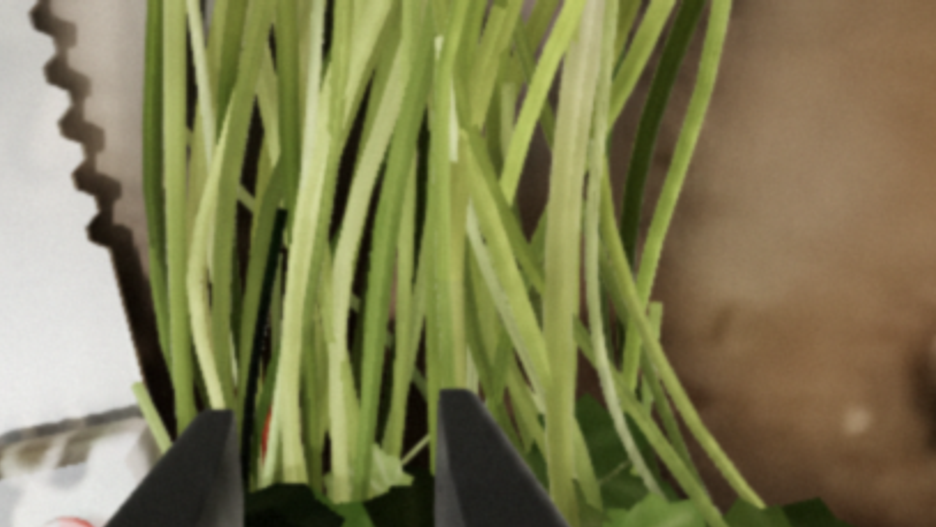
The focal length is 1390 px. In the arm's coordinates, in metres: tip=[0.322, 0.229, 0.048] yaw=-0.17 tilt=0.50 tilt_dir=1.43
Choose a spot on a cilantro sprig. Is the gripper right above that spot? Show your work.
Cilantro sprig: pixel (587, 60)
Going straight down, the gripper lands at: (356, 338)
Gap right in the picture ~ 0.027 m
Gap up in the picture ~ 0.035 m
Picture right, in the arm's axes = (cos(yaw), sin(yaw)) = (cos(-0.17), sin(-0.17)) = (0.986, -0.169)
Picture up, in the arm's axes = (-sin(yaw), cos(yaw)) = (0.169, 0.986)
Move = gap right * picture right + gap up * picture up = 0.027 * (0.986, -0.169) + 0.035 * (0.169, 0.986) = (0.033, 0.030) m
Target = tip + move = (0.322, 0.229) + (0.033, 0.030) = (0.355, 0.259) m
Length of the move = sqrt(0.033**2 + 0.030**2) = 0.045 m
Lined up (within 0.02 m)? 0.045 >= 0.02, so no
